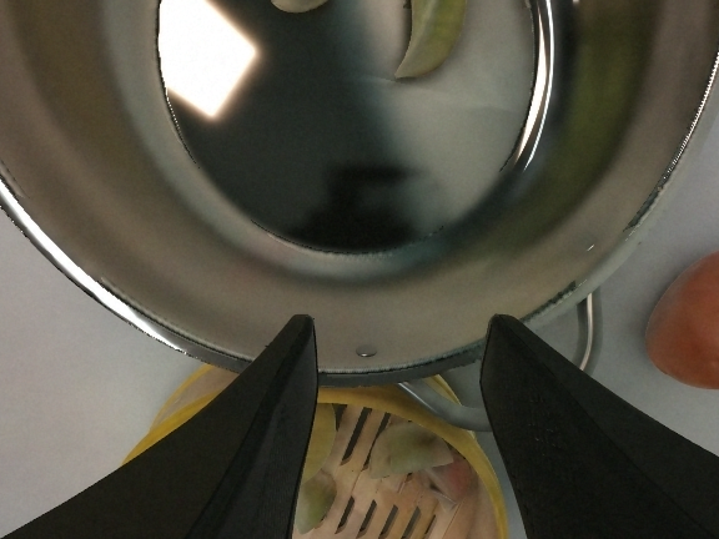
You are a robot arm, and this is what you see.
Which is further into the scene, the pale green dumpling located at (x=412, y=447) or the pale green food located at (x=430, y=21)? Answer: The pale green dumpling.
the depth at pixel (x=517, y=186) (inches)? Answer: 7.8 in.
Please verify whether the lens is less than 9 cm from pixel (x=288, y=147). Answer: No.
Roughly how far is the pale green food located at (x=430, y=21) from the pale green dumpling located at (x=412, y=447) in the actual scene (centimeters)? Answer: 21.4 cm.
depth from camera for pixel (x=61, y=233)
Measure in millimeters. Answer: 133 mm.
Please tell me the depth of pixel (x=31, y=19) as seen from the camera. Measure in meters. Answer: 0.143 m.
